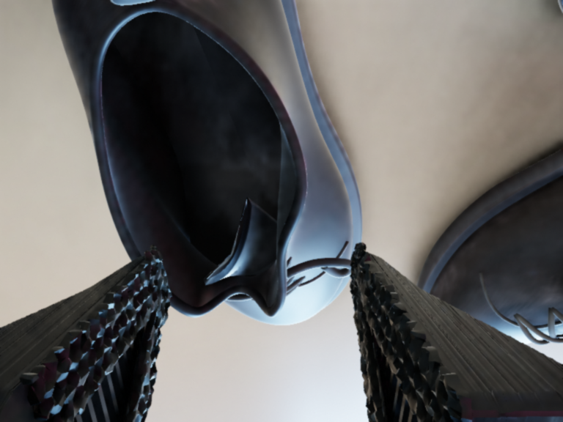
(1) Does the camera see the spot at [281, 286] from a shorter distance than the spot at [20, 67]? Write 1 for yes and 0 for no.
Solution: 1
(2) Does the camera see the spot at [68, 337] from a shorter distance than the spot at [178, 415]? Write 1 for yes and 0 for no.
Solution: 1
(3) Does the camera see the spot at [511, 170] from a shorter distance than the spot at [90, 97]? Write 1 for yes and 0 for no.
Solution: 0
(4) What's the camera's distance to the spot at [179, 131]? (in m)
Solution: About 0.261 m
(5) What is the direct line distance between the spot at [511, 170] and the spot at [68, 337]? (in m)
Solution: About 0.283 m
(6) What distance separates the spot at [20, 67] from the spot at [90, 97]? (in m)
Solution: About 0.136 m
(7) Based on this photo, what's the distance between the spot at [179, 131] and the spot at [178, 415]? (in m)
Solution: About 0.303 m
